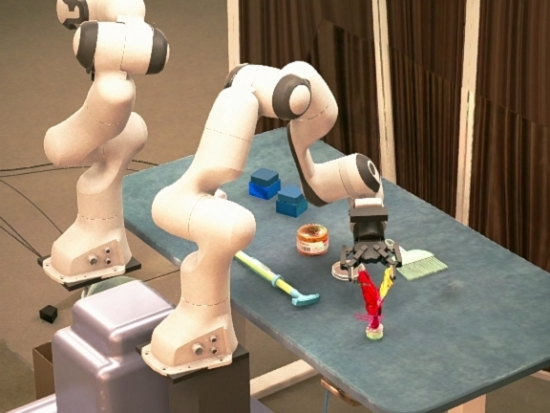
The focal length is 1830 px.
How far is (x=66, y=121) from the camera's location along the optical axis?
439.4 centimetres

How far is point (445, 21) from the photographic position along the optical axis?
5054 millimetres

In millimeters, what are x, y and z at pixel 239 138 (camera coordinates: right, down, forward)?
(-79, -151, 4069)

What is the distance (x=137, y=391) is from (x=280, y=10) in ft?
5.394

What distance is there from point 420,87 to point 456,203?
35.7 cm

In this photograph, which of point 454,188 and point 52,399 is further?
point 454,188

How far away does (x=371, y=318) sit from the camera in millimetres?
4260

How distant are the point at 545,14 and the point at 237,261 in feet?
3.361

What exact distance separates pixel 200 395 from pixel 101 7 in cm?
92.6

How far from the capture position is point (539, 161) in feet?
16.253

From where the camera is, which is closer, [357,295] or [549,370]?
[357,295]

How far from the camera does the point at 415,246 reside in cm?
466.9

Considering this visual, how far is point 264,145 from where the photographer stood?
17.061 ft

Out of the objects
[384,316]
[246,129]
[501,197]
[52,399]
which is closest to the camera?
[246,129]

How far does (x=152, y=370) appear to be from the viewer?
14.217ft

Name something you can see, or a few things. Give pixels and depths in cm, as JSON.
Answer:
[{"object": "blue cube", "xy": [262, 178], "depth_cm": 489.1}, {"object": "pale green hand brush", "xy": [423, 267], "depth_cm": 456.3}, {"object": "colourful feathery ornament", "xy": [373, 307], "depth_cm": 424.3}, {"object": "long yellow-green rod", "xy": [299, 299], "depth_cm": 439.8}, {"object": "jar", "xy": [310, 246], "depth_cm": 460.8}]

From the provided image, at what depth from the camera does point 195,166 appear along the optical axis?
13.318 feet

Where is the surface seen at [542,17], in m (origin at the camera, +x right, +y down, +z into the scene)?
(0.694, -0.489, 4.747)
